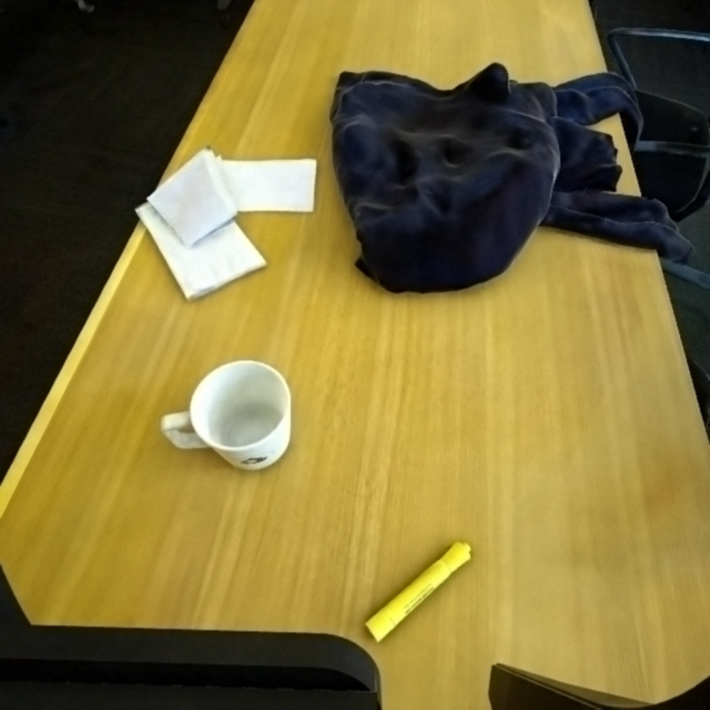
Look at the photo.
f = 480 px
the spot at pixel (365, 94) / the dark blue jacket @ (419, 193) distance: 0.28 m
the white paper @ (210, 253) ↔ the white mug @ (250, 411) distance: 0.26 m
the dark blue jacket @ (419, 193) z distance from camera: 0.65 m
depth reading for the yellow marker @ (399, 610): 0.43 m
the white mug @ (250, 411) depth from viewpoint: 0.54 m
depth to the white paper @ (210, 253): 0.67 m
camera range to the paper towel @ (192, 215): 0.68 m
